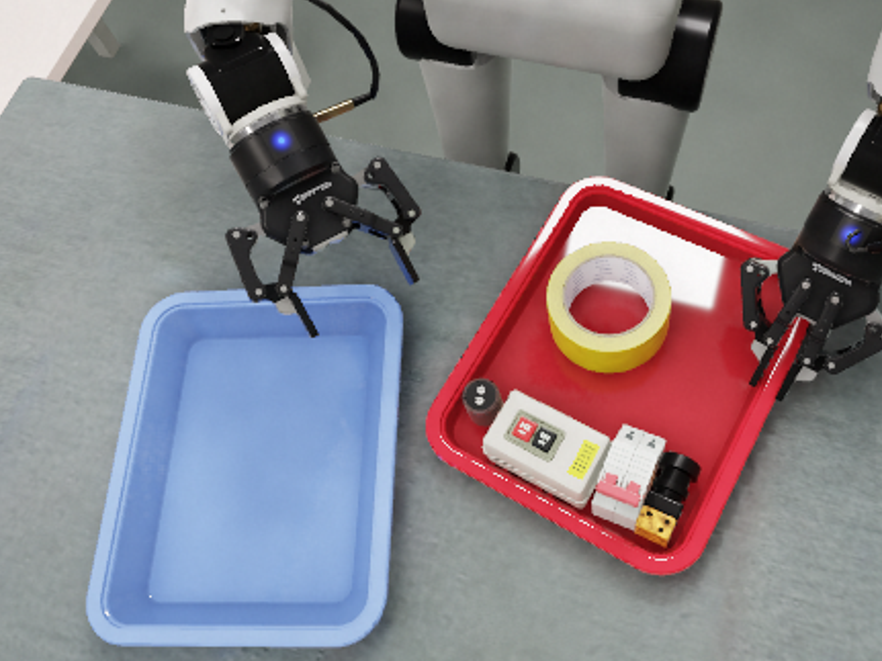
Please work out how wide the yellow tape at (563, 285) is.
106 millimetres

Report the longest visible dimension of the white circuit breaker at (614, 486).
79 millimetres

Any idea how wide the white circuit breaker at (614, 486) is?
39 millimetres

Estimate the true distance between the blue tray at (269, 547) and the off-white switch box at (547, 461).
258 millimetres

What's the distance from my viewpoint to the blue tray at (269, 547)?
794 millimetres

